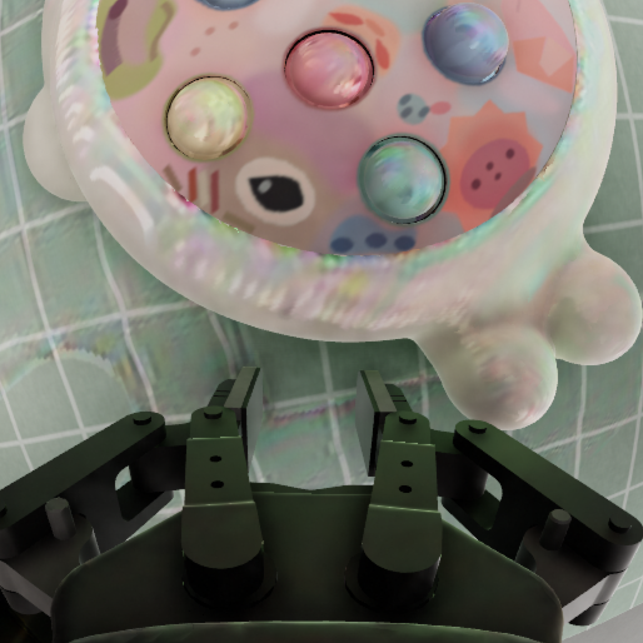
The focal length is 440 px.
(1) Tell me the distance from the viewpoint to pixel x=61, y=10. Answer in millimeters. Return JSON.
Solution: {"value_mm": 98}
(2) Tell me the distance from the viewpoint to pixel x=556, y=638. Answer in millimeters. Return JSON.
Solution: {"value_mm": 47}
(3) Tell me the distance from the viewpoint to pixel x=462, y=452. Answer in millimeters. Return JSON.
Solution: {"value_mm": 107}
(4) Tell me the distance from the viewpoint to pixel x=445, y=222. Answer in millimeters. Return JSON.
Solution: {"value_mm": 111}
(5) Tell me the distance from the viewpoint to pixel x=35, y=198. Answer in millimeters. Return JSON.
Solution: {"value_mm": 152}
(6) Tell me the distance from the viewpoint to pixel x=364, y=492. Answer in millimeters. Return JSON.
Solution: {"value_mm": 87}
